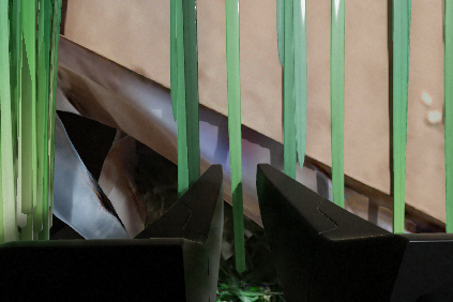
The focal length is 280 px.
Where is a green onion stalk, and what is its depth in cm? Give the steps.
Location: (297, 82)
Edges: (276, 28), (306, 28)
Apparent size = 306 - 276 = 30 px
True size ≈ 1.2 cm
Depth = focal length · true size / apparent size = 280 · 1.2 / 30 = 11.2 cm
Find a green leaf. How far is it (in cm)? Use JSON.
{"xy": [235, 112], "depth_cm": 11.7}
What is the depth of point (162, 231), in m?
0.060
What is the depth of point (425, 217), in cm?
12.7
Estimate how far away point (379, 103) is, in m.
0.116
